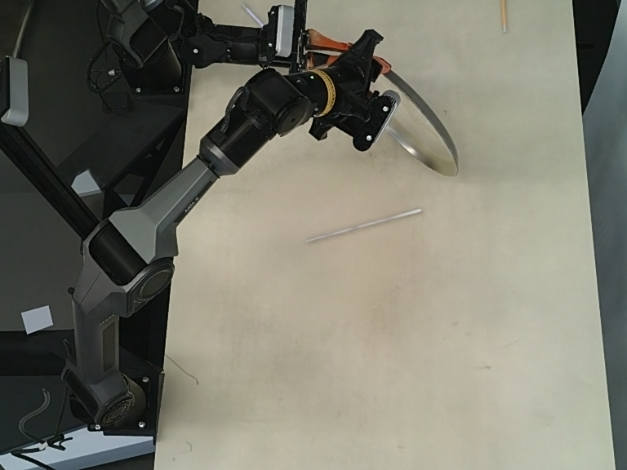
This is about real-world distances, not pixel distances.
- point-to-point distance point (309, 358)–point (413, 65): 0.57 meters
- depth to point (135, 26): 1.38 meters
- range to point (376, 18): 1.59 meters
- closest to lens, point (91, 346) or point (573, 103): point (91, 346)
